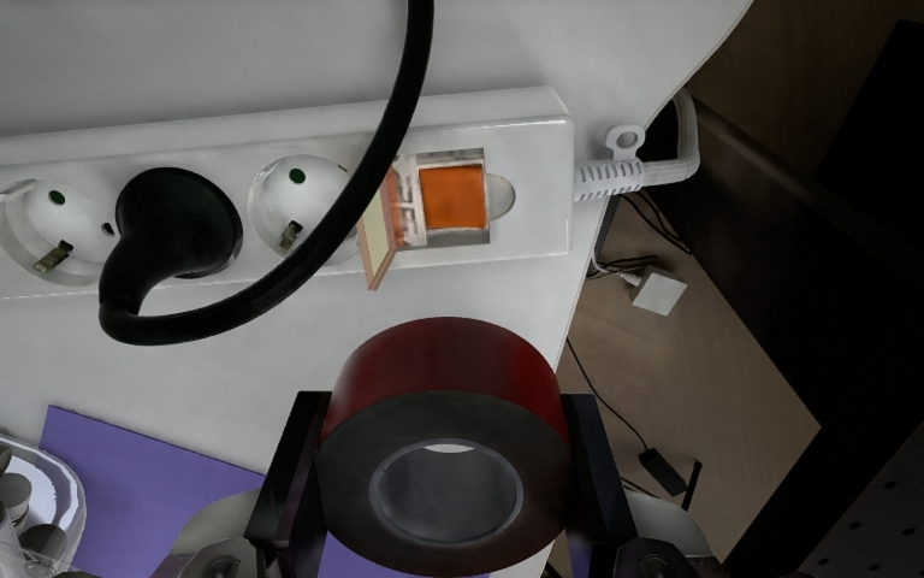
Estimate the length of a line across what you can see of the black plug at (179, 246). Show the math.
Real size ~ 3.2 cm
Endpoints: (119, 233), (229, 257)
Size in the image = sqrt((229 - 119)**2 + (257 - 233)**2) = 113 px
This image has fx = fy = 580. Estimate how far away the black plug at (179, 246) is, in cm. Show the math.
Depth = focal length * real size / size in the image = 580 * 3.2 / 113 = 16.4 cm
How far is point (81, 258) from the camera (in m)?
0.211
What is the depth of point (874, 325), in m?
0.352
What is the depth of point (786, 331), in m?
0.428
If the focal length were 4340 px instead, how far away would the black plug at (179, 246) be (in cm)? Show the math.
Depth = focal length * real size / size in the image = 4340 * 3.2 / 113 = 122.9 cm
